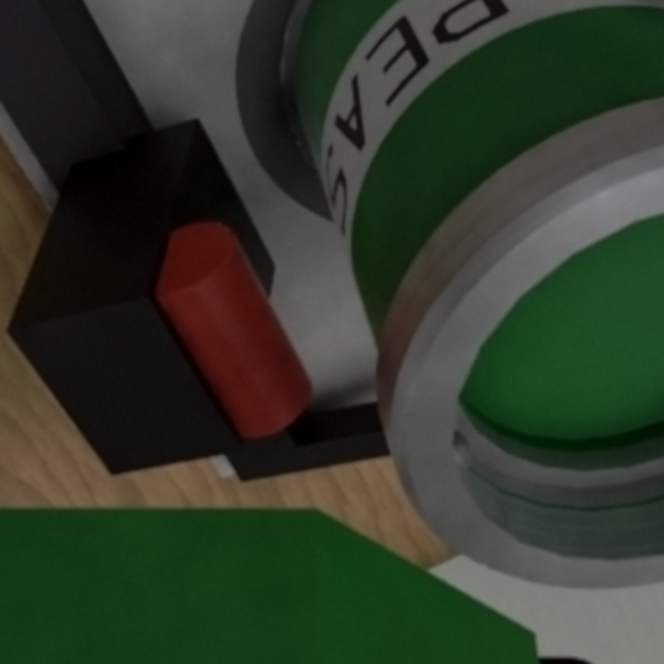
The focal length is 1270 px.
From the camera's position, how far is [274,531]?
0.088m

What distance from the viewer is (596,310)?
12.9 cm

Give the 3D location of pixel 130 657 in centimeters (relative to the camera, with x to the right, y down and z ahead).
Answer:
(-1.3, 2.1, 8.1)

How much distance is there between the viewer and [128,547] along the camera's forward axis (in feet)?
0.284

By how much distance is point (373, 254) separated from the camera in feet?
0.413

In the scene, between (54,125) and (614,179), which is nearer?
(614,179)

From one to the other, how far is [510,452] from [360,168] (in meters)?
0.033

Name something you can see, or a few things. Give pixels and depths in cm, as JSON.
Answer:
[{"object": "green tin", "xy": [540, 144], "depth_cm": 10.6}]

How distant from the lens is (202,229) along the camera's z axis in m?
0.142

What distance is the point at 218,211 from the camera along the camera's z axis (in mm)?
159

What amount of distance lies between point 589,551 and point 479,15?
0.055 m

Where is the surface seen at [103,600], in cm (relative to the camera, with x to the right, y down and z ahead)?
(-1.5, 1.8, 8.4)

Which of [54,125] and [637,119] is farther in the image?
[54,125]

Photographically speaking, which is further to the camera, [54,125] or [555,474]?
[54,125]

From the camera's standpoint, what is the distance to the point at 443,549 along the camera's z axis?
252mm

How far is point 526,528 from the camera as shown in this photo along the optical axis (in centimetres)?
12.7
